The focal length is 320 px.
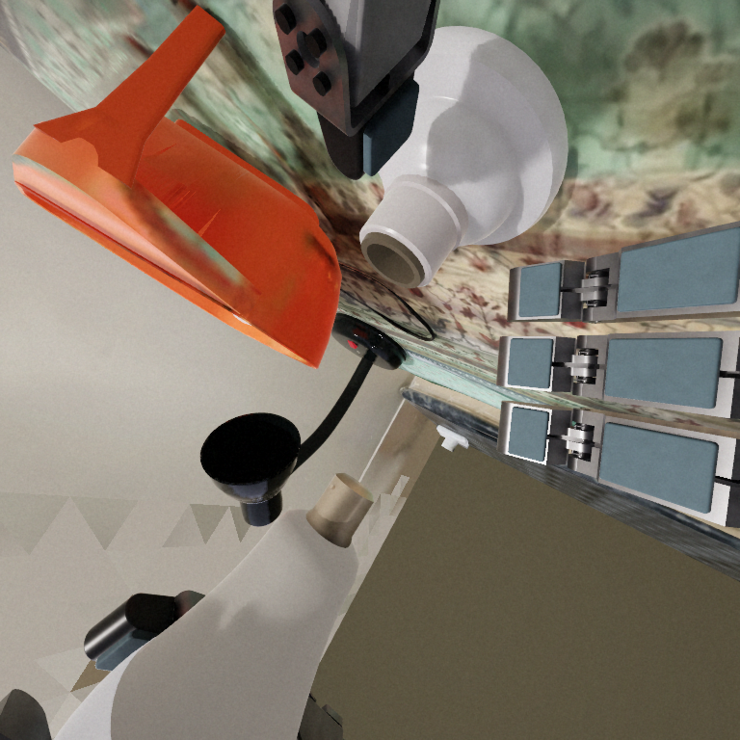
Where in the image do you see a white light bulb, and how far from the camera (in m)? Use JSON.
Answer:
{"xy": [203, 685], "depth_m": 0.102}

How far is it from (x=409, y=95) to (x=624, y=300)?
101mm

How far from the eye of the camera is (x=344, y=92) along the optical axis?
7.0 centimetres

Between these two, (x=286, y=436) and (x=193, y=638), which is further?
(x=286, y=436)

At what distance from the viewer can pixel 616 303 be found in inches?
4.82

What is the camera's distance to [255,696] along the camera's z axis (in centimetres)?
10.2

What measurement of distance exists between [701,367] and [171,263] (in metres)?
0.241

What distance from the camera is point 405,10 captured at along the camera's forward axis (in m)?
0.067

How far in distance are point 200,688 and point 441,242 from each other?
0.181 m

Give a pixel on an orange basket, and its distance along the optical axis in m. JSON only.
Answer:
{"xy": [180, 233], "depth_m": 0.174}

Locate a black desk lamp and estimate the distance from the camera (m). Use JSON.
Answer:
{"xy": [262, 441], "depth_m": 0.510}

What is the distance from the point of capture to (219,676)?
102mm

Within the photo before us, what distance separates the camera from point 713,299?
0.316ft

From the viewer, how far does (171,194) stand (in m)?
0.213

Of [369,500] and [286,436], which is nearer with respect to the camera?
[369,500]

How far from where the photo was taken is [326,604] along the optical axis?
0.116 m

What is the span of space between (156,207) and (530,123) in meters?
0.176

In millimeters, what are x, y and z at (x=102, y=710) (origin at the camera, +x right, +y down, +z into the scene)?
(-88, 112, 104)

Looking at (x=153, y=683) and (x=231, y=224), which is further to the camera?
(x=231, y=224)

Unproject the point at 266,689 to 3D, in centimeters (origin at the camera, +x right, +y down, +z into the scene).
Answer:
(-3.4, 10.5, 10.4)
